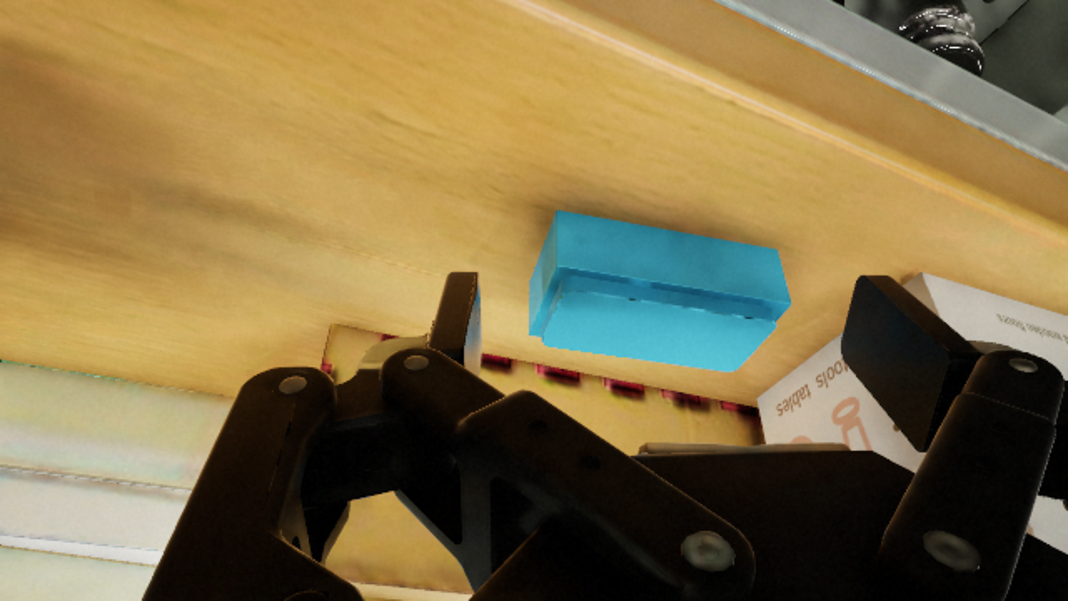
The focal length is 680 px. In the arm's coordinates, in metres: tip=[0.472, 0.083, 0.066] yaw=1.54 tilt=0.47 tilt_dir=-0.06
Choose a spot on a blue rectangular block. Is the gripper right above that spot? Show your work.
Blue rectangular block: at (644, 266)
Going straight down, the gripper lands at: (647, 220)
Error right in the image ≈ -0.002 m
Error up in the image ≈ -0.001 m
Image right, in the arm's axes = (cos(yaw), sin(yaw)) = (cos(1.54), sin(1.54)) = (0.031, 1.000)
Image up, in the arm's axes = (-sin(yaw), cos(yaw)) = (-1.000, 0.031)
Move = error right * image right + error up * image up = -0.002 * (0.031, 1.000) + (-0.001) * (-1.000, 0.031) = (0.001, -0.002) m
Goal = tip + move = (0.472, 0.083) + (0.001, -0.002) = (0.473, 0.081) m
Distance to move = sqrt(0.001^2 + (-0.002)^2) = 0.002 m
Lined up (within 0.02 m)? 0.002 < 0.02, so yes
